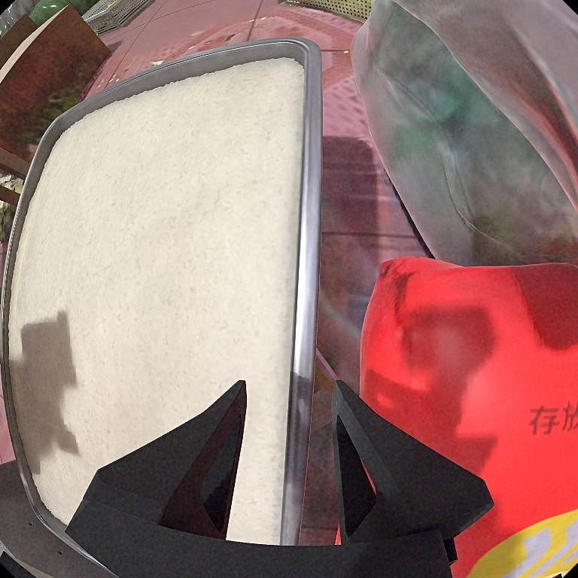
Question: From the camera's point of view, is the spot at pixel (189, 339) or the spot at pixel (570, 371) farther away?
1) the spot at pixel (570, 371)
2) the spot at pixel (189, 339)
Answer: 2)

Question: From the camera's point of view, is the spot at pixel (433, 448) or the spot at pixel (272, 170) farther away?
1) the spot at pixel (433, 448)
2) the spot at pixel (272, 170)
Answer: 2)

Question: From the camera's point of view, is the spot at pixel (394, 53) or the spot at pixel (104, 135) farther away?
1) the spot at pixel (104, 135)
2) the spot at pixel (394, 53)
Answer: 1)

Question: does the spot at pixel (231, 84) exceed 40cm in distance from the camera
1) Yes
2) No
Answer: 2)

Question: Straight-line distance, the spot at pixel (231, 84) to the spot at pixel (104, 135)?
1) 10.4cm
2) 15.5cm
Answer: 2)

